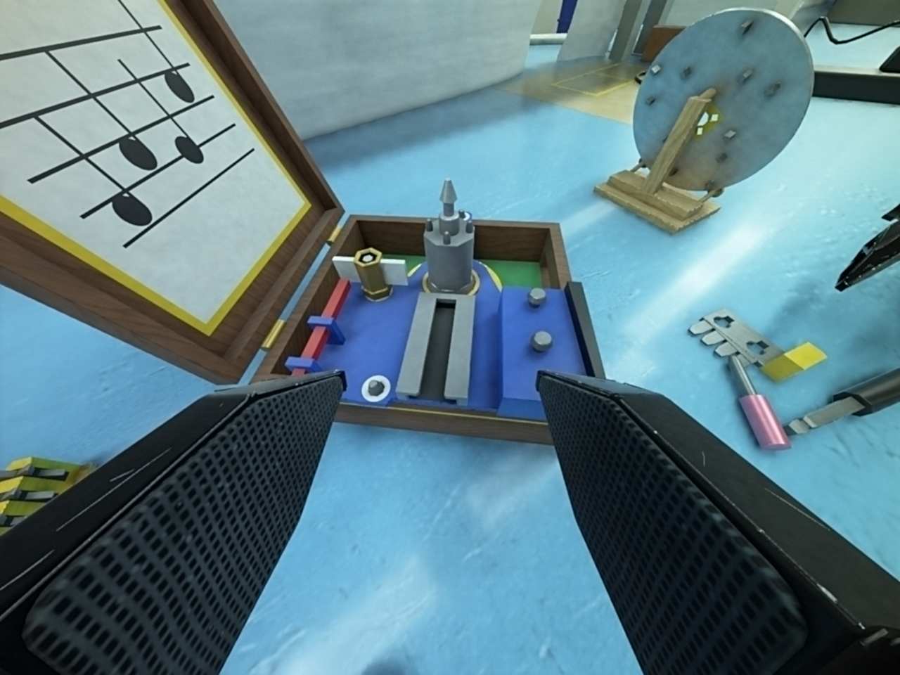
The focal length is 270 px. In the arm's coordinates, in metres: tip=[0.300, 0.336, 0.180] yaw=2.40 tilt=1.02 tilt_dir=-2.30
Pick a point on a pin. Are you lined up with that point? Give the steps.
Pin: at (778, 438)
Spot straight below the gripper: (449, 457)
Error right in the image ≈ 0.169 m
Error up in the image ≈ 0.006 m
Image right, in the arm's axes = (cos(yaw), sin(yaw)) = (cos(2.40), sin(2.40)) = (-0.737, 0.675)
Image up, in the arm's axes = (-sin(yaw), cos(yaw)) = (-0.675, -0.737)
Move = error right × image right + error up × image up = 0.169 × (-0.737, 0.675) + 0.006 × (-0.675, -0.737) = (-0.129, 0.110) m
Goal = tip + move = (0.300, 0.336) + (-0.129, 0.110) = (0.171, 0.446) m
Length of the move = √((-0.129)² + 0.110²) = 0.170 m
Lined up (within 0.02 m)? 0.170 ≥ 0.02, so no
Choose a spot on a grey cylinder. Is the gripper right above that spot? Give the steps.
Grey cylinder: at (441, 264)
Spot straight below the gripper: (449, 457)
Error right in the image ≈ -0.002 m
Error up in the image ≈ 0.075 m
Image right, in the arm's axes = (cos(yaw), sin(yaw)) = (cos(2.40), sin(2.40)) = (-0.737, 0.675)
Image up, in the arm's axes = (-sin(yaw), cos(yaw)) = (-0.675, -0.737)
Move = error right × image right + error up × image up = -0.002 × (-0.737, 0.675) + 0.075 × (-0.675, -0.737) = (-0.049, -0.057) m
Goal = tip + move = (0.300, 0.336) + (-0.049, -0.057) = (0.251, 0.279) m
Length of the move = √((-0.049)² + (-0.057)²) = 0.075 m
Lined up (within 0.02 m)? 0.075 ≥ 0.02, so no
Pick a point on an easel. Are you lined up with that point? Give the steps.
Easel: at (692, 207)
Spot straight below the gripper: (449, 457)
Error right in the image ≈ 0.230 m
Error up in the image ≈ 0.215 m
Image right, in the arm's axes = (cos(yaw), sin(yaw)) = (cos(2.40), sin(2.40)) = (-0.737, 0.675)
Image up, in the arm's axes = (-sin(yaw), cos(yaw)) = (-0.675, -0.737)
Move = error right × image right + error up × image up = 0.230 × (-0.737, 0.675) + 0.215 × (-0.675, -0.737) = (-0.315, -0.003) m
Goal = tip + move = (0.300, 0.336) + (-0.315, -0.003) = (-0.015, 0.333) m
Length of the move = √((-0.315)² + (-0.003)²) = 0.315 m
Lined up (within 0.02 m)? 0.315 ≥ 0.02, so no
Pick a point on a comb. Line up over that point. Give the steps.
Comb: at (806, 352)
Spot straight below the gripper: (449, 457)
Error right in the image ≈ 0.214 m
Error up in the image ≈ 0.054 m
Image right, in the arm's axes = (cos(yaw), sin(yaw)) = (cos(2.40), sin(2.40)) = (-0.737, 0.675)
Image up, in the arm's axes = (-sin(yaw), cos(yaw)) = (-0.675, -0.737)
Move = error right × image right + error up × image up = 0.214 × (-0.737, 0.675) + 0.054 × (-0.675, -0.737) = (-0.194, 0.105) m
Goal = tip + move = (0.300, 0.336) + (-0.194, 0.105) = (0.106, 0.441) m
Length of the move = √((-0.194)² + 0.105²) = 0.221 m
Already lined up (within 0.02 m)? 0.221 ≥ 0.02, so no
